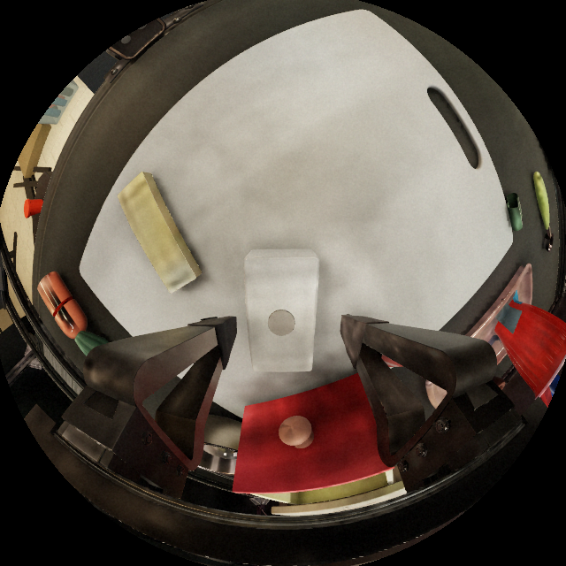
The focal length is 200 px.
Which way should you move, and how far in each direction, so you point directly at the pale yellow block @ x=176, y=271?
0.069 metres left / 0.023 metres up
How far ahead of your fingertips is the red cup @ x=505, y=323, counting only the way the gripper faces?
approx. 0.013 metres
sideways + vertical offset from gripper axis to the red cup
0.266 metres right / 0.036 metres down
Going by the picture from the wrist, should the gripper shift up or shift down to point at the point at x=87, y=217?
up
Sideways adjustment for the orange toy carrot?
0.234 metres left
